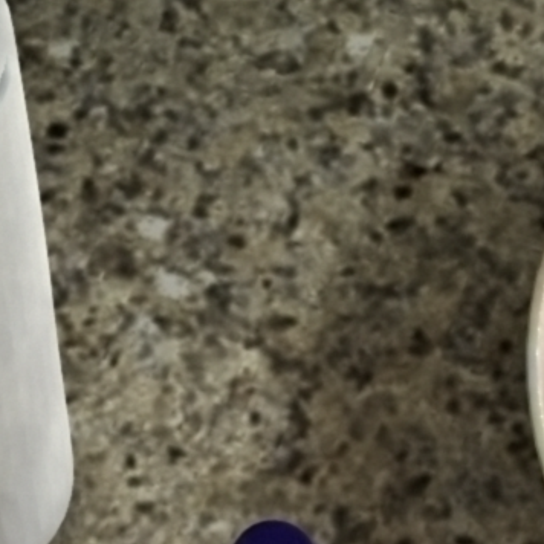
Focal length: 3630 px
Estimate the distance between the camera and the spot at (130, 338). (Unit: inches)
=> 47.5
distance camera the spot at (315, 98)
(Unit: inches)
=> 49.2
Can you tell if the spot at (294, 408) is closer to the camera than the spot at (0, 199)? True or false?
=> False.
